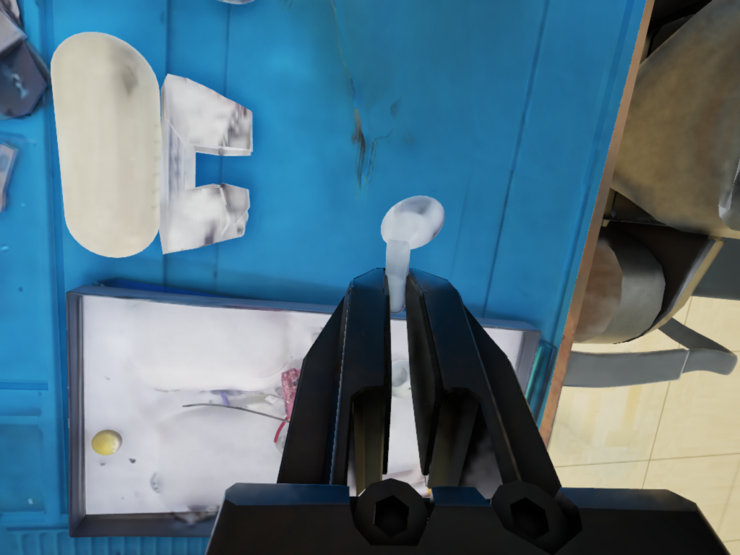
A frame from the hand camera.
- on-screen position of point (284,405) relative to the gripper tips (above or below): below
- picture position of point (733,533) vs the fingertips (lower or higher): lower
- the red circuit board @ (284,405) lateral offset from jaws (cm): 4.4 left
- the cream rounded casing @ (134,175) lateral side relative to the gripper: left
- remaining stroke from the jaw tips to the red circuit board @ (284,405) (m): 0.012
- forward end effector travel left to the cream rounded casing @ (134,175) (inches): 0.2
